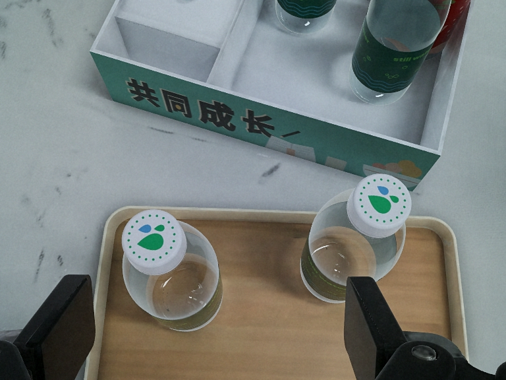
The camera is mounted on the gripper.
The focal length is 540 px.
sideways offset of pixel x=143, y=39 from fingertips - 89 mm left.
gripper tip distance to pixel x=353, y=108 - 387 mm.
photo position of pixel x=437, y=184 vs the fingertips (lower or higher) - Higher.
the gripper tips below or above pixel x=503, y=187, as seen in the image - Below.
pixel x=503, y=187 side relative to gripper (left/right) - Right.
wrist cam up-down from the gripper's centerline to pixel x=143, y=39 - 70 mm up.
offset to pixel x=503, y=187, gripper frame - 241 mm right, then 61 mm down, then 328 mm forward.
